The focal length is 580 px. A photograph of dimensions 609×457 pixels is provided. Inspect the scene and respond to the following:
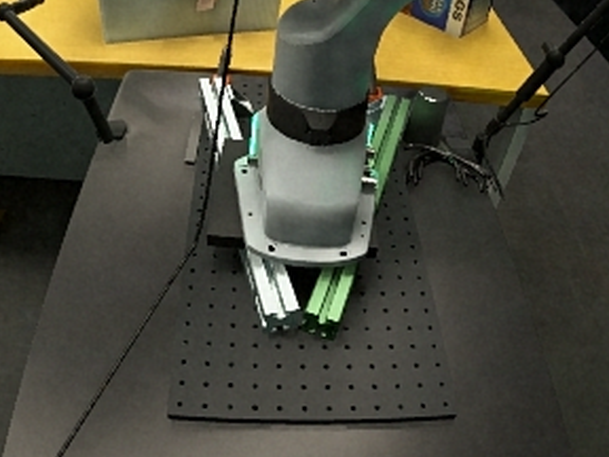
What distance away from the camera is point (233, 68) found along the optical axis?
1035 mm

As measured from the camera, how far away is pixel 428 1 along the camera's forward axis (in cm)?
121.9

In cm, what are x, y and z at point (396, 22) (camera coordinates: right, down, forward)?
(21.0, -46.1, 124.2)

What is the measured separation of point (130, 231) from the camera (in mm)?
738

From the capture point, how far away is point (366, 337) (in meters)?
0.655

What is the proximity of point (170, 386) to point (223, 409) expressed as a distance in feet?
0.199

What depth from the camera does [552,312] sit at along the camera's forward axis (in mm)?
1653

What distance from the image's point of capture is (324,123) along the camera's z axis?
0.608 meters

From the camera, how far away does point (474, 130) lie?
2253 millimetres

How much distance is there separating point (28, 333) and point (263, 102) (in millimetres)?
947

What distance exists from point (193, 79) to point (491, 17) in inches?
31.03

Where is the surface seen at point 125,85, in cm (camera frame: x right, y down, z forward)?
(-31.2, -24.4, 96.0)

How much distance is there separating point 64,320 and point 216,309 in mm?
179

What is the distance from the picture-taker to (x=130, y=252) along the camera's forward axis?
71.4cm
